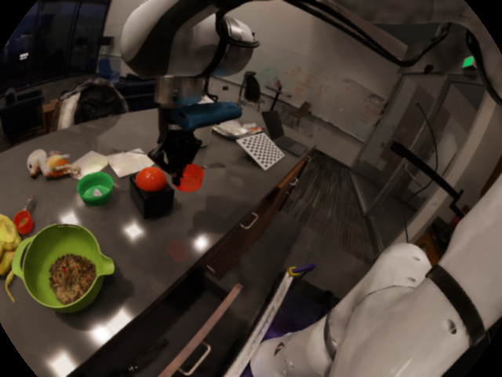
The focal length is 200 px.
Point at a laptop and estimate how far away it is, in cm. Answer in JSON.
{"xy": [296, 147], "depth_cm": 133.4}
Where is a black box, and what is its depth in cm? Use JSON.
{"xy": [147, 185], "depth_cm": 44.7}
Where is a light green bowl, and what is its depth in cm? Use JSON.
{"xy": [53, 245], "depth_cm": 26.1}
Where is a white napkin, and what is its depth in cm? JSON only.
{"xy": [132, 161], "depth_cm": 64.2}
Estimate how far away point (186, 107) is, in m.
0.255
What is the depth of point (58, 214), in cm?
35.4
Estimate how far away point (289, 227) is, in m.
2.084
